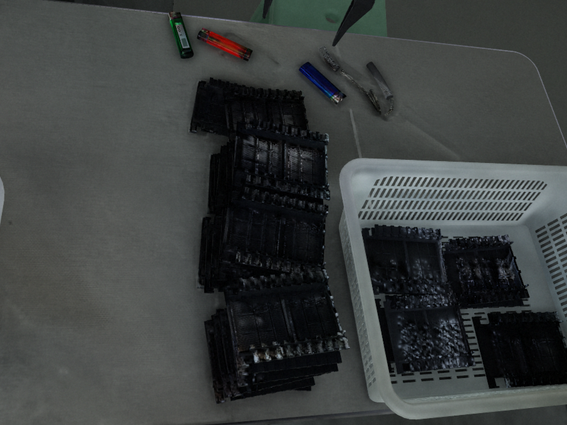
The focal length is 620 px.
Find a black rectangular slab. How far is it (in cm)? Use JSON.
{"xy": [473, 274], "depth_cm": 84.2}
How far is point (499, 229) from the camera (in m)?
0.919
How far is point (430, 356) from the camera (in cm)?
74.9
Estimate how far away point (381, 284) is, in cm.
79.3
